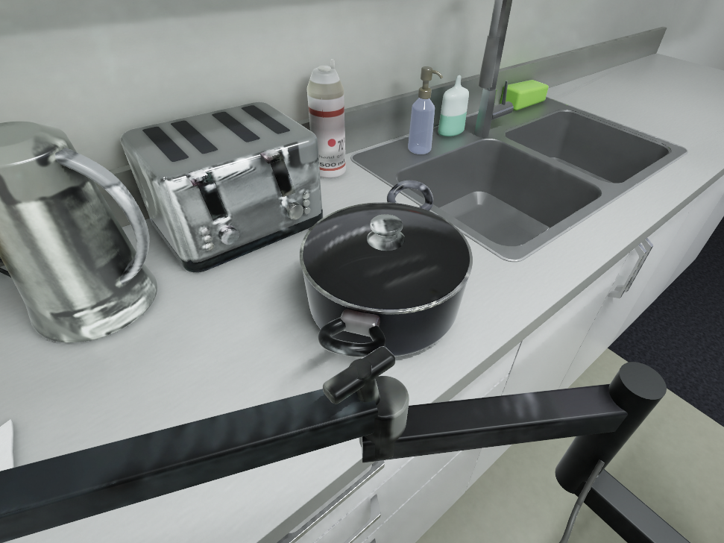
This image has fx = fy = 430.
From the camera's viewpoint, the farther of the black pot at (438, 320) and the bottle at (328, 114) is the bottle.
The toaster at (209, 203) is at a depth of 685 millimeters.
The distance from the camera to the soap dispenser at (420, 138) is 1043 millimeters.
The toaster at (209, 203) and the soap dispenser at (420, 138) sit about 564 millimeters from each other.
